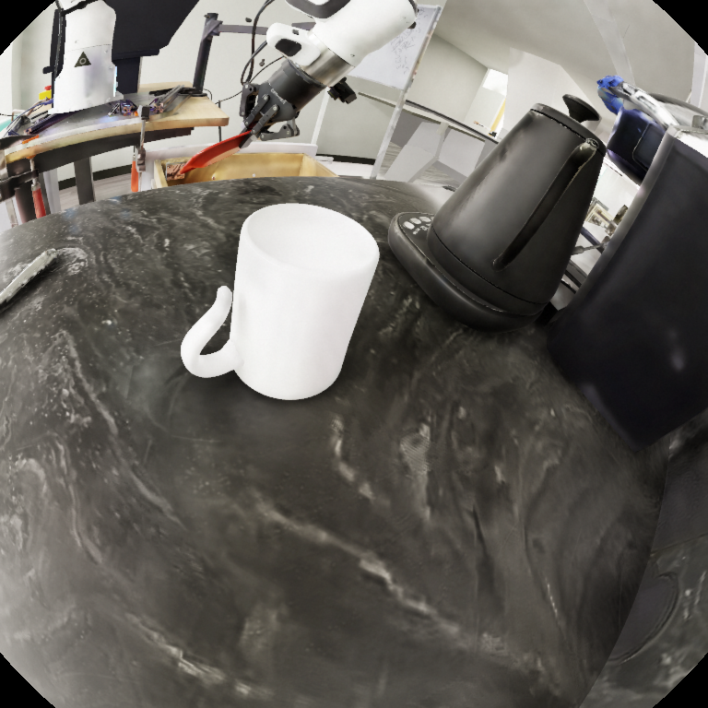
Operator: For my depth test, please say which of the white mug at (x=279, y=282) and the knife at (x=46, y=261) is the farther object.
Robot: The knife.
Operator: Is it the case that the spot at pixel (x=403, y=574) lies farther from the camera than the black gooseneck kettle at (x=508, y=220)?
Robot: Nope.
Operator: Tell me which of the spot at pixel (x=687, y=401) and the kettle lid at (x=580, y=107) is more distant from the lens.
Robot: The spot at pixel (x=687, y=401).
